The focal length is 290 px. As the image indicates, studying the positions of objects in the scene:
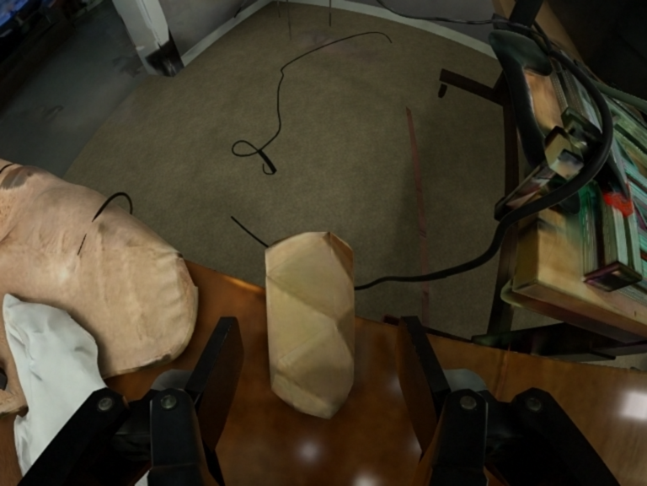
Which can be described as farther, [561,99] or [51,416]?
[561,99]

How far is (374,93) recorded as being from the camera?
49.04 inches

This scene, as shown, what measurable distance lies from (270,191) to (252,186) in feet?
0.25

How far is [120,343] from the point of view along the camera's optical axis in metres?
0.12

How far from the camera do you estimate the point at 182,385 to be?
0.227 ft

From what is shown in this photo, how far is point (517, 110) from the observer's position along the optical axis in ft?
0.63

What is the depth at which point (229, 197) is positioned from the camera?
1040 millimetres

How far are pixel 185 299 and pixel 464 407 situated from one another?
122 mm

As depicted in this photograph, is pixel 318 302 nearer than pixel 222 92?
Yes

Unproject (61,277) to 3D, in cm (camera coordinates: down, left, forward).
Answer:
(2.1, 15.8, 12.3)

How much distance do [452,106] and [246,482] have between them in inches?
60.37

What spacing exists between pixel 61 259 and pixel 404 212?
100.3 cm

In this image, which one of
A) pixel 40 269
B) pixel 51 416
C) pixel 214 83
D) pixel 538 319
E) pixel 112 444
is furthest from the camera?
pixel 214 83

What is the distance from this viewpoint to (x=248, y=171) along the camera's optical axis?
108.1 centimetres

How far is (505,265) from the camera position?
68.9 centimetres

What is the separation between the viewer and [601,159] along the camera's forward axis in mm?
108

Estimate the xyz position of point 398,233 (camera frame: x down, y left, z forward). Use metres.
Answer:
(-0.034, -0.260, 0.982)
